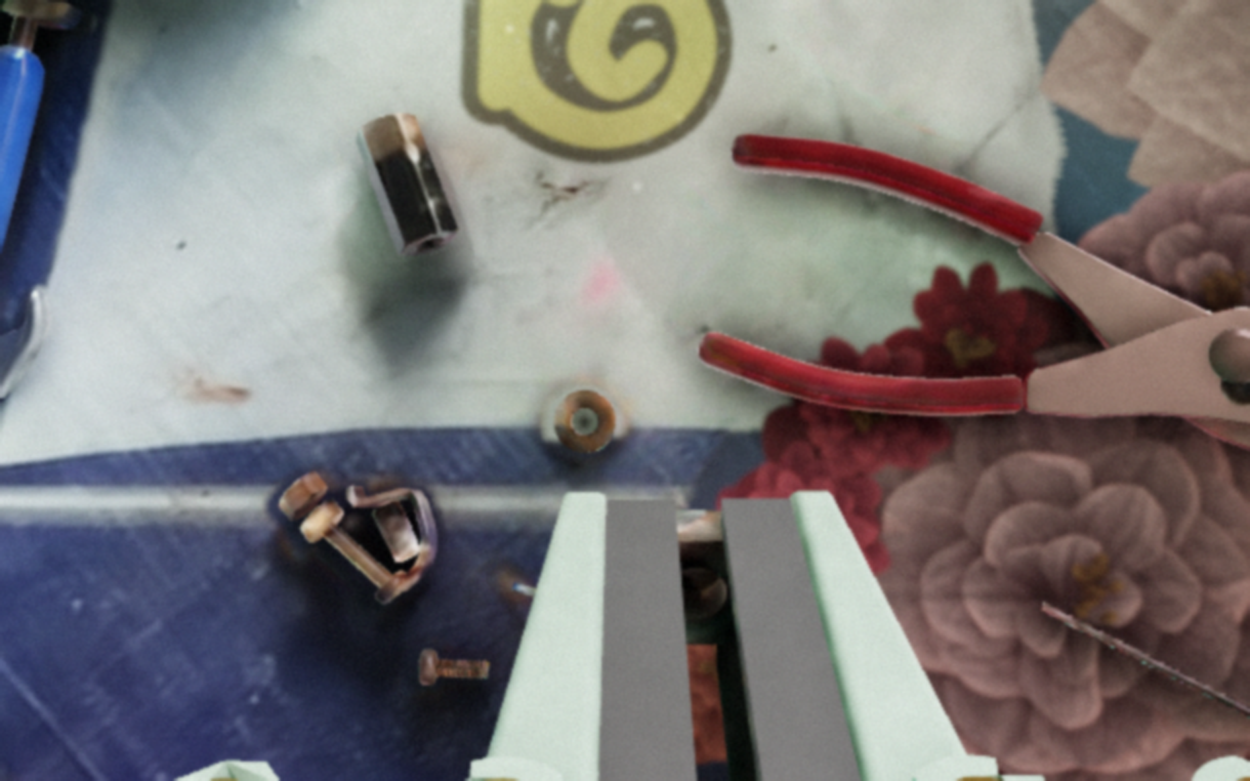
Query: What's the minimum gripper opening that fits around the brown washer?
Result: roughly 15 mm
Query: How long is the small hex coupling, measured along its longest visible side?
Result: roughly 34 mm
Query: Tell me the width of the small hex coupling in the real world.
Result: roughly 16 mm
